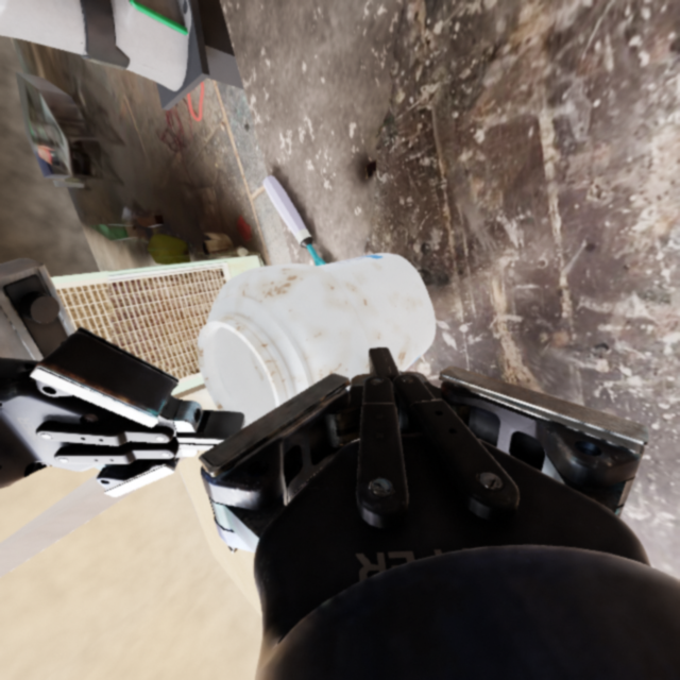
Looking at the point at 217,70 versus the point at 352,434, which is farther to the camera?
the point at 217,70

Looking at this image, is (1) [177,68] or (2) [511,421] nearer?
(2) [511,421]

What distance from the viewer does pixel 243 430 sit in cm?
9.2

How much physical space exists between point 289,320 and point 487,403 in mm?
101

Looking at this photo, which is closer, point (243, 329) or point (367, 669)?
point (367, 669)

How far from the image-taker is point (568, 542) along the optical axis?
60 mm

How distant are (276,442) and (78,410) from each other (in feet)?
0.48

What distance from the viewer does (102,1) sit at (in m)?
0.40

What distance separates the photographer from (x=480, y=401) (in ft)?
0.35

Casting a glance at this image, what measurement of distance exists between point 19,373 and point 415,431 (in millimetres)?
214

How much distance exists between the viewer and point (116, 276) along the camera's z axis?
1.17 m

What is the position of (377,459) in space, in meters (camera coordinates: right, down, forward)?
(0.010, 0.031, 0.076)

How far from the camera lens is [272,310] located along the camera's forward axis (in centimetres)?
16.2

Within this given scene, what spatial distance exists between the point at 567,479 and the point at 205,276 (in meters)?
1.53

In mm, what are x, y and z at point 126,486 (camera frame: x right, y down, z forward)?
(-148, 101, 204)

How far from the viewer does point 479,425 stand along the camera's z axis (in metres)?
0.12

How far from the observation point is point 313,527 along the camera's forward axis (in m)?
0.07
